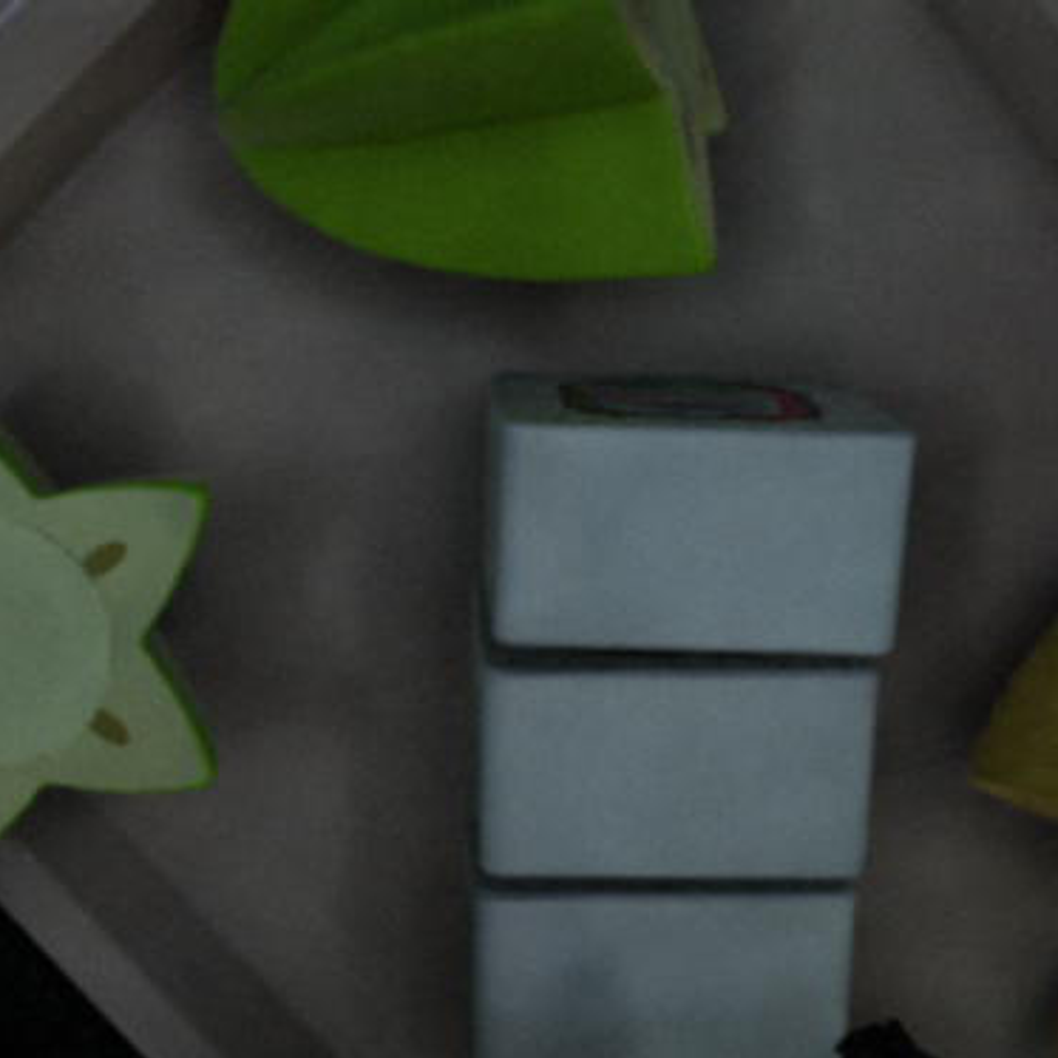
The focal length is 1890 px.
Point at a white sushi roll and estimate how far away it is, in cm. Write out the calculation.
Pixel: (650, 497)
Endpoints: (485, 507), (907, 519)
Size in pixels = √((907 − 485)² + (519 − 507)²) = 422 px
Physical size ≈ 3.9 cm
Distance = focal length × physical size ÷ size in pixels = 1890 × 3.9 ÷ 422 = 17.5 cm
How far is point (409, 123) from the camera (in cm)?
17.0
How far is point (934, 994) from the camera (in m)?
0.23
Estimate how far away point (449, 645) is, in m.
0.21
